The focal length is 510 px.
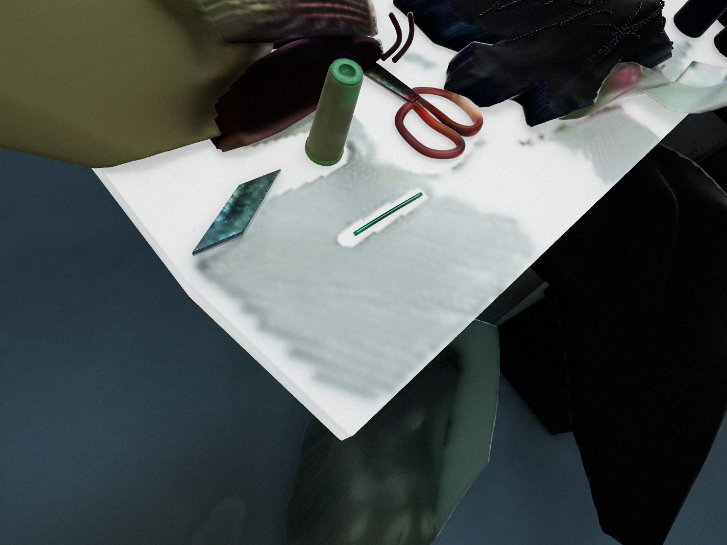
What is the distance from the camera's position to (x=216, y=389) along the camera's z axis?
1138 mm

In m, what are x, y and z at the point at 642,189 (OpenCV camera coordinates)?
(0.565, -0.169, 1.028)

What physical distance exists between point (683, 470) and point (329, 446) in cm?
61.7

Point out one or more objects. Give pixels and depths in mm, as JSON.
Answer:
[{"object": "dark teal flat parallelogram", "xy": [238, 203], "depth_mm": 493}, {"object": "olive green cylinder", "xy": [338, 120], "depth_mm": 488}]

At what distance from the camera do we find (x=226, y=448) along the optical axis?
1.096 metres

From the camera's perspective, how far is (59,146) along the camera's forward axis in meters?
0.467

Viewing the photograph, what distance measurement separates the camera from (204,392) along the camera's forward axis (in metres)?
1.130

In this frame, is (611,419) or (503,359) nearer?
(611,419)

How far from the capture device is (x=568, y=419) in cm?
120.5

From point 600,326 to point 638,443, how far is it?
0.205 m

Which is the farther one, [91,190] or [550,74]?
[91,190]

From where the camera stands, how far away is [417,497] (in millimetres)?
941

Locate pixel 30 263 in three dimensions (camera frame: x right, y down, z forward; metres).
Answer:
(-0.751, -0.021, 1.146)

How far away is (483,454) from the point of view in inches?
40.75

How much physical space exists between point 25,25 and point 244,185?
0.244 m

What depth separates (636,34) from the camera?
0.672 meters

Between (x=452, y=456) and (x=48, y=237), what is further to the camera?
(x=48, y=237)

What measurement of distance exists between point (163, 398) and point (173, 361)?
8.4 cm
